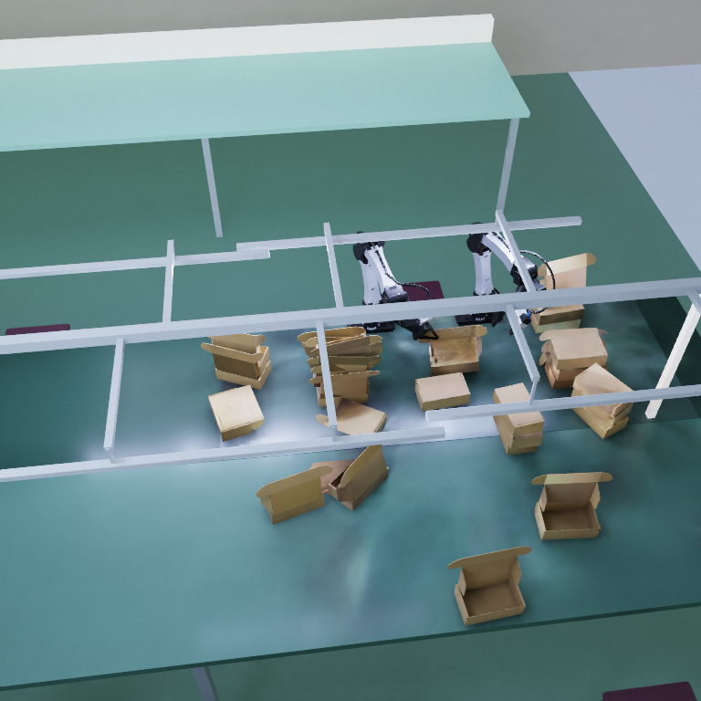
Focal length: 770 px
(1) For this image, determine the depth of the brown box near <557, 507>.
Solution: 2.62 metres.
(2) Distance of the surface at <93, 451> from the lens?
Solution: Somewhere near 2.81 metres.
(3) Compute the norm of the vector from the surface at <248, 454> to the brown box near <557, 507>.
Solution: Somewhere around 1.15 metres.
(4) Distance between the surface at <303, 623> and the surface at <488, 480> please
Solution: It comes to 0.82 metres.
